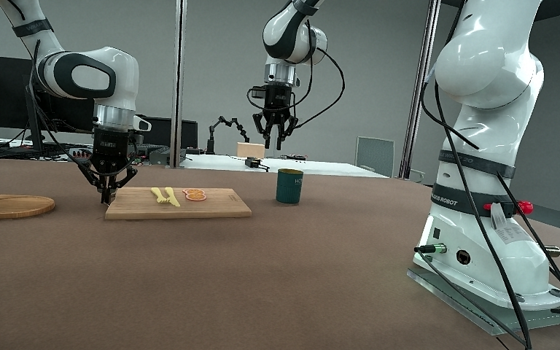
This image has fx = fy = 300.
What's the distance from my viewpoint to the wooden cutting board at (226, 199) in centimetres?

I'd say 86.1 centimeters.

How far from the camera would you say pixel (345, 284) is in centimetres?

It's about 50.1 centimeters away.

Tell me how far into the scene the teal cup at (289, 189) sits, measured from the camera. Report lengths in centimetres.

I'd say 93.5 centimeters.

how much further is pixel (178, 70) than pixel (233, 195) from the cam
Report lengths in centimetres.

It's 34.1 centimeters deeper.

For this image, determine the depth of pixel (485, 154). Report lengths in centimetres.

Close to 48.7 centimeters.

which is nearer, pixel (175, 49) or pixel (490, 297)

Pixel (490, 297) is nearer.

